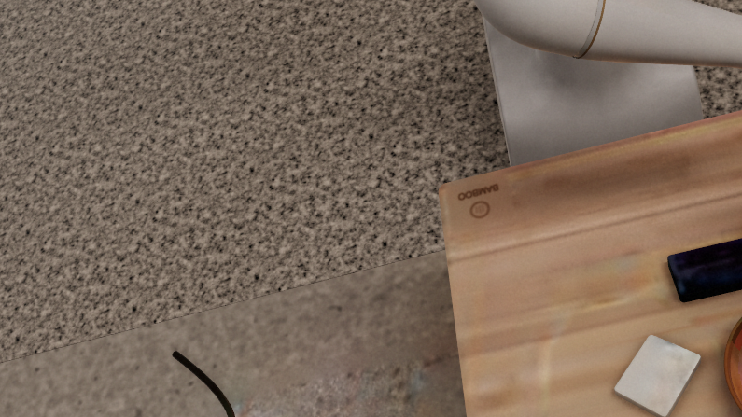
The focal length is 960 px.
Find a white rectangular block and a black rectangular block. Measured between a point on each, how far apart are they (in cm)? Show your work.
White rectangular block: pixel (674, 367), depth ≈ 123.2 cm
Black rectangular block: pixel (705, 274), depth ≈ 127.0 cm
Gap across the image ≈ 13.0 cm
Depth gap = 127.0 - 123.2 = 3.8 cm
Total distance = sqrt(gap across the image^2 + depth gap^2) = sqrt(13.0^2 + 3.8^2) = 13.5 cm
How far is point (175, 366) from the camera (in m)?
2.010
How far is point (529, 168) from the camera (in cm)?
145.5
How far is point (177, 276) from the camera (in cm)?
211.9
